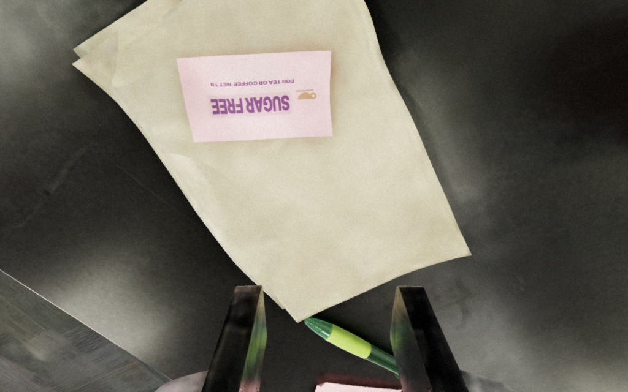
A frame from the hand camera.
I'm about to grab the pink sugar-free packet at (294, 89). How wide is it (centimetres)?
=> 3.5 centimeters
Which is farther away in this picture, the brown paper at (375, 176) or the green pen at (387, 359)?
=> the green pen
What is the longest measurement of the pink sugar-free packet at (294, 89) (centimetres)?
=> 6.1 centimeters
